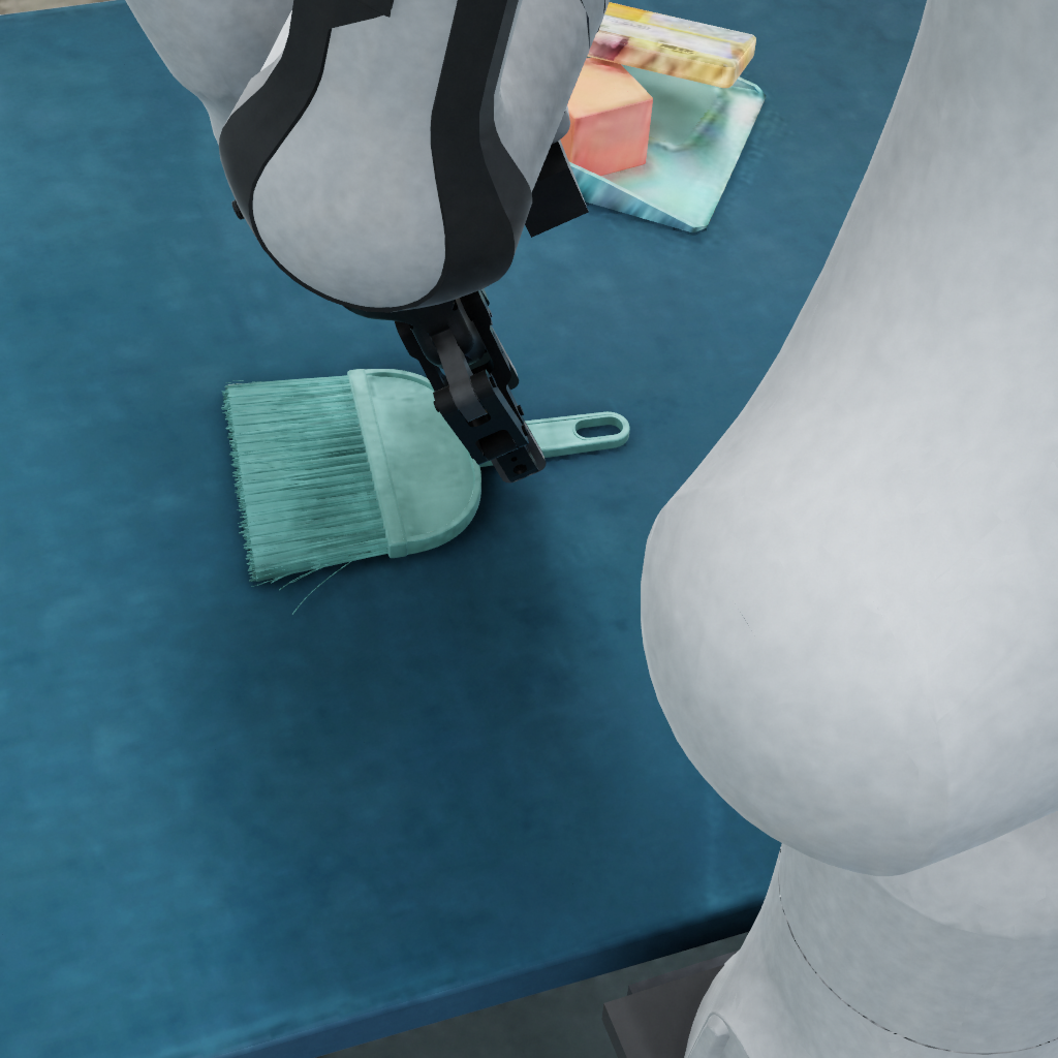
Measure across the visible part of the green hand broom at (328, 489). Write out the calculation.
True span ≈ 11.5 cm
Edge pixels: (239, 502), (480, 468)
Span in the image = √((480 − 239)² + (502 − 468)²) = 243 px
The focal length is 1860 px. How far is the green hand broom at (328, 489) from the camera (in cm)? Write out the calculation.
Distance from the camera = focal length × true span ÷ span in the image = 1860 × 11.5 ÷ 243 = 88.0 cm
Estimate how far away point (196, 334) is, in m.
0.951
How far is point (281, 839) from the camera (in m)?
0.755
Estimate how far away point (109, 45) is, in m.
1.114
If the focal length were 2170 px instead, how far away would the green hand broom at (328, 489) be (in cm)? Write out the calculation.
Distance from the camera = focal length × true span ÷ span in the image = 2170 × 11.5 ÷ 243 = 102.7 cm
